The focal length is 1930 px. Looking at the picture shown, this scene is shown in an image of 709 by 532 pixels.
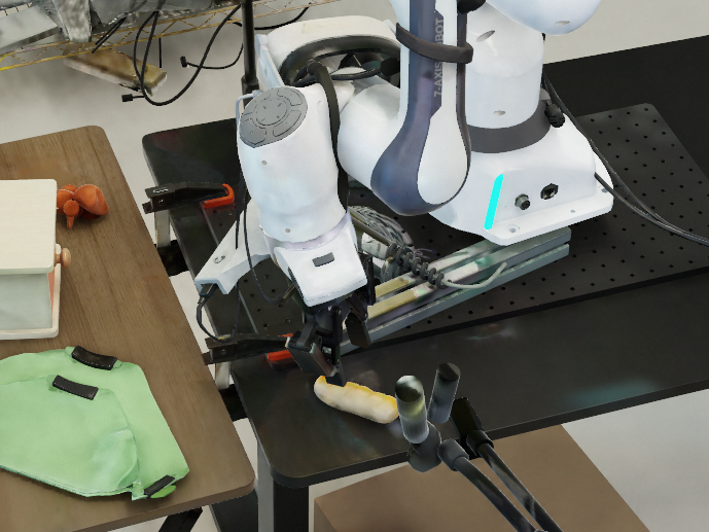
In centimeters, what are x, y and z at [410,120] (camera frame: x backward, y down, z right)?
(-176.2, -13.2, 5.1)

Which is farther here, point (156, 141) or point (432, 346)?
point (156, 141)

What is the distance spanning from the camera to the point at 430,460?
1980 mm

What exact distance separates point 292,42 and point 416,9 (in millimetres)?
589

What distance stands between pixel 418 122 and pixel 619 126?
2.399 feet

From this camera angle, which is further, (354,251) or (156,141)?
(156,141)

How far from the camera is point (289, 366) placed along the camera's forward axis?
6.955ft

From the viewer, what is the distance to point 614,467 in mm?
3008

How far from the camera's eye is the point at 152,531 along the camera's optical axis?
9.423ft

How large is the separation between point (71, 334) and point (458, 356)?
0.434m

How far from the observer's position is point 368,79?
6.071ft

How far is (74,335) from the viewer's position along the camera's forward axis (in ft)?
7.099

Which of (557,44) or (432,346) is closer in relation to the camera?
(432,346)

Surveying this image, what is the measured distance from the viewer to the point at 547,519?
1.895 meters

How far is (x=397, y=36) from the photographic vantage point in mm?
1744

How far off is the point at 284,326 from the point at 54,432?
0.934 feet

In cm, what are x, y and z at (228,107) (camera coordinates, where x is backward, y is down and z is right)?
(-362.5, -29.7, -23.6)
